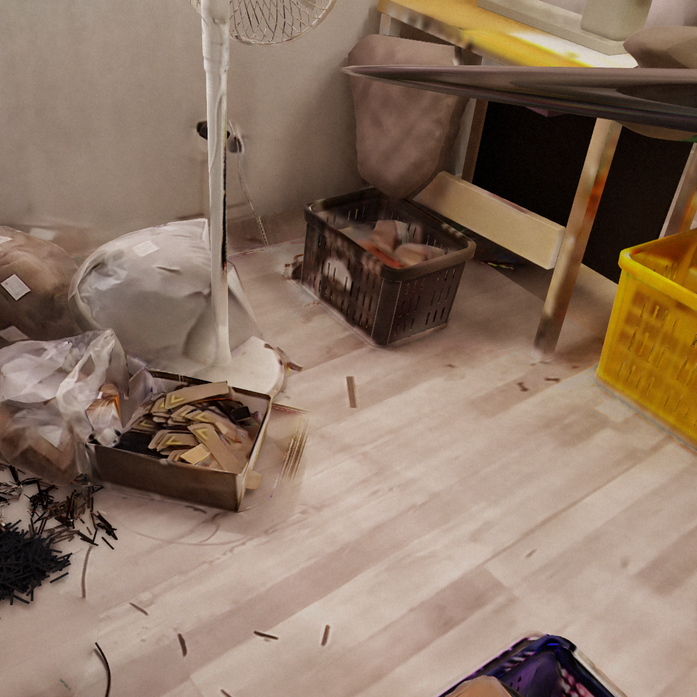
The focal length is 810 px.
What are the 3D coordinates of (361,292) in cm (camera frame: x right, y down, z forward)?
(3.6, -15.4, 223.3)

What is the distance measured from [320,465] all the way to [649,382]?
2.908 feet

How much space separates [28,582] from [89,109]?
1191 mm

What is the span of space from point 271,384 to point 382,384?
300 millimetres

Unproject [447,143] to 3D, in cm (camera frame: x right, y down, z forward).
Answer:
(27.9, -57.9, 229.6)

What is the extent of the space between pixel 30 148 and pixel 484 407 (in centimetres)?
131.8

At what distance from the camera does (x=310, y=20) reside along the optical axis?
232.0 centimetres

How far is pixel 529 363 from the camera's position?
227.2 centimetres

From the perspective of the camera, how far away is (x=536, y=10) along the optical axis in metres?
2.315

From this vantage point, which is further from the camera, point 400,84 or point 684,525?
point 684,525

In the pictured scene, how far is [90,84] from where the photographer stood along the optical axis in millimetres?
2041

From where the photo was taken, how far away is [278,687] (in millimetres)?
1393

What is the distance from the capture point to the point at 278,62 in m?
2.331

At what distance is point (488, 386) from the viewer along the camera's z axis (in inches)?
85.13

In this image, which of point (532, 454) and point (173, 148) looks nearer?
point (532, 454)

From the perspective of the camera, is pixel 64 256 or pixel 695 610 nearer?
pixel 695 610

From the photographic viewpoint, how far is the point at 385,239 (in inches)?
90.68
